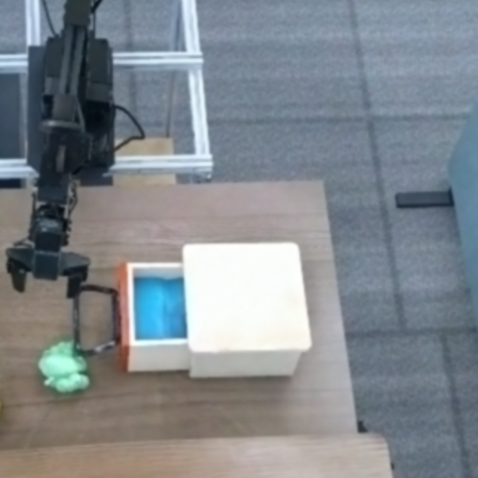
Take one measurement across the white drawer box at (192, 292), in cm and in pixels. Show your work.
Real size ≈ 17.2 cm
Opposite edges: (192, 245), (192, 376)
Apparent size = 376 - 245 = 131 px
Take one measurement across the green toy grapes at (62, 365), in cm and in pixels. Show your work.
Real size ≈ 6.3 cm
Opposite edges: (56, 346), (71, 391)
Apparent size = √((71 - 56)² + (391 - 346)²) = 47 px
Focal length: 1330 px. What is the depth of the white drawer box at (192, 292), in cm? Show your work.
Distance = focal length × real size / apparent size = 1330 × 17.2 / 131 = 174.6 cm
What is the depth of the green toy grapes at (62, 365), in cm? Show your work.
Distance = focal length × real size / apparent size = 1330 × 6.3 / 47 = 178.3 cm
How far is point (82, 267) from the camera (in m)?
1.604
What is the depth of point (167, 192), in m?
1.872
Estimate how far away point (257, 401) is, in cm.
174.0
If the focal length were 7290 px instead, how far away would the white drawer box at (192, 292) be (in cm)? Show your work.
Distance = focal length × real size / apparent size = 7290 × 17.2 / 131 = 957.2 cm
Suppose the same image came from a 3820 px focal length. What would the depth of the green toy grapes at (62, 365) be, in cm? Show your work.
Distance = focal length × real size / apparent size = 3820 × 6.3 / 47 = 512.0 cm
